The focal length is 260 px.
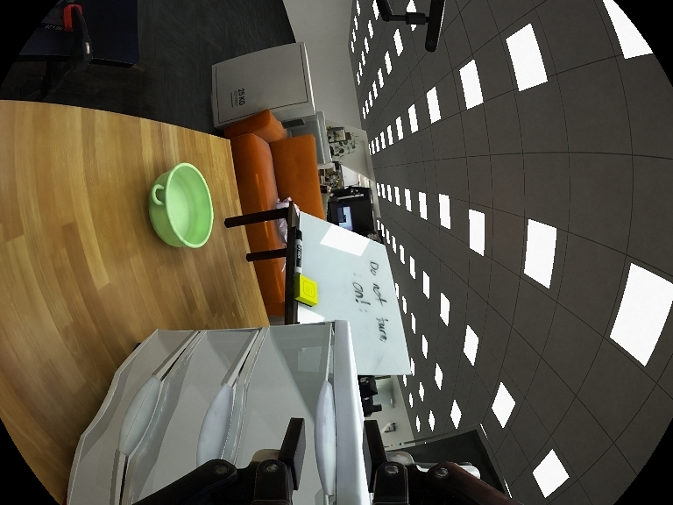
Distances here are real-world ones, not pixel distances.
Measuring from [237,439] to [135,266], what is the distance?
308 mm

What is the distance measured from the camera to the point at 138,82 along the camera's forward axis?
93.5cm

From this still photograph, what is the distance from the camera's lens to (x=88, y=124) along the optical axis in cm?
19.9

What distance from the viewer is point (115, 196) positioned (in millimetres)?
269

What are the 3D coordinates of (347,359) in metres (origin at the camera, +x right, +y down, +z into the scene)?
(0.009, 0.086, 0.196)

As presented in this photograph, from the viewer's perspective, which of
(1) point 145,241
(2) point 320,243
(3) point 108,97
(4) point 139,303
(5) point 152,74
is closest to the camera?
(4) point 139,303

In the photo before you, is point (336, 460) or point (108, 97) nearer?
point (336, 460)

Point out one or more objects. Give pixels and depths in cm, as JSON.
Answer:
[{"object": "dark brown small stand", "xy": [293, 220], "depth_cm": 63.0}, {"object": "yellow eraser", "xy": [302, 295], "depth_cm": 47.8}, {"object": "green bowl", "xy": [192, 226], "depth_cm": 47.0}]

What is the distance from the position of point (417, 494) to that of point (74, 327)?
13.72 inches

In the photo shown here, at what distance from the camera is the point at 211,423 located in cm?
13.8

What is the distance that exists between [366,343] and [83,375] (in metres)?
0.517

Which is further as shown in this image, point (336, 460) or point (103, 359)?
point (103, 359)

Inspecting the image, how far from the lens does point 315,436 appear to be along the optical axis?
12.6 cm

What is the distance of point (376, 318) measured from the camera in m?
0.599

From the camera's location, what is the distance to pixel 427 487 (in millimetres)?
64

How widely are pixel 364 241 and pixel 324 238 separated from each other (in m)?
0.147

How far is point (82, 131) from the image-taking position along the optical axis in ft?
0.631

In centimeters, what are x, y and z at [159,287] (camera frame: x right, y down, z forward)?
(-29.6, 5.8, 36.0)
